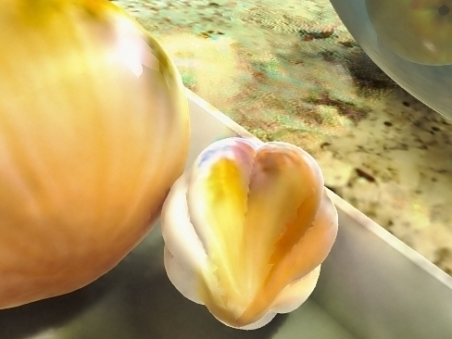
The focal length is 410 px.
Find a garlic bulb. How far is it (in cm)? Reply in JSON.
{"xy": [220, 250], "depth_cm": 9.2}
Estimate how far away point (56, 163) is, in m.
0.085
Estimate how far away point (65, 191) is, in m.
0.087
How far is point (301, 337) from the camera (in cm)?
12.8
